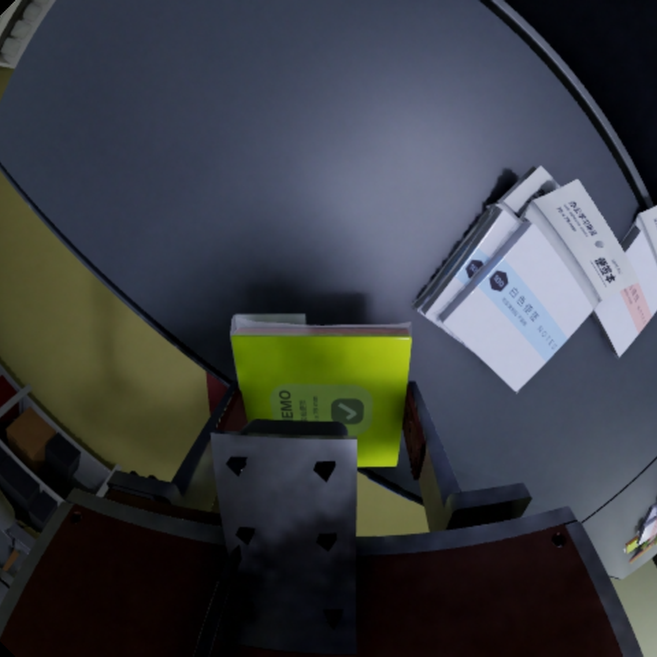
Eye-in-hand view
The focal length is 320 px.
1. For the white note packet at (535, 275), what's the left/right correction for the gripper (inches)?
4.7 inches to the right
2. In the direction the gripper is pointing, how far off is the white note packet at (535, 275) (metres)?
0.030 metres
